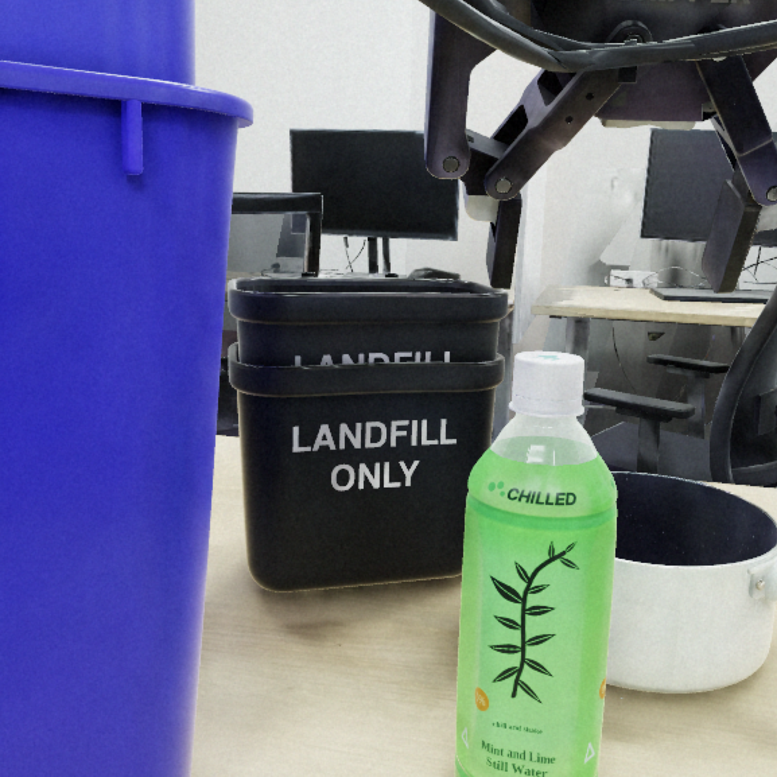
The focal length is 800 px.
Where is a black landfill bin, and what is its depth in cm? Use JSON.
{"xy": [397, 504], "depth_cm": 54.7}
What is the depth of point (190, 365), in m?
0.297
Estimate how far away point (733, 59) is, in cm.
23.6
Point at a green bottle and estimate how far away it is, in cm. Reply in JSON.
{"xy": [567, 535], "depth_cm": 32.0}
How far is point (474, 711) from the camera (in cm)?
34.8
